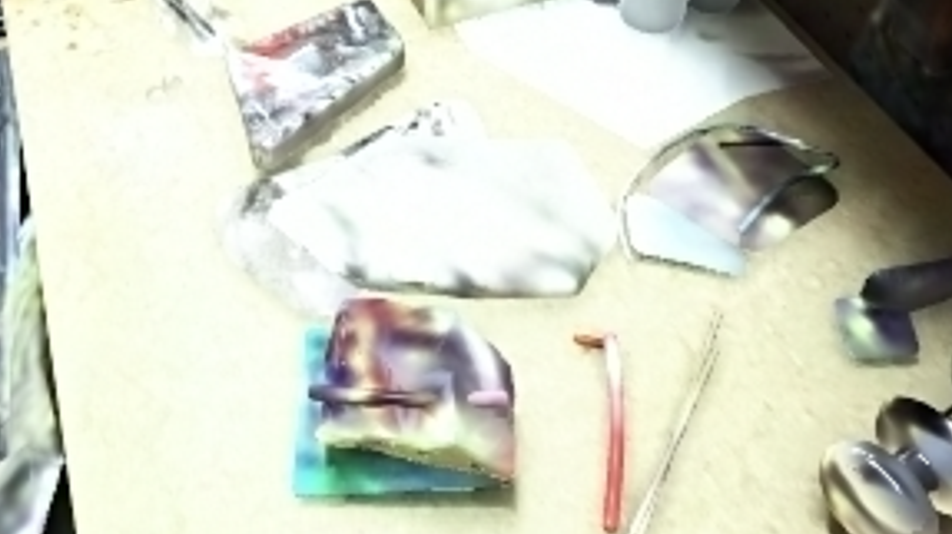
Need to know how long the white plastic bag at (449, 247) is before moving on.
21.6 cm

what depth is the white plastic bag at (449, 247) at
56.5 cm

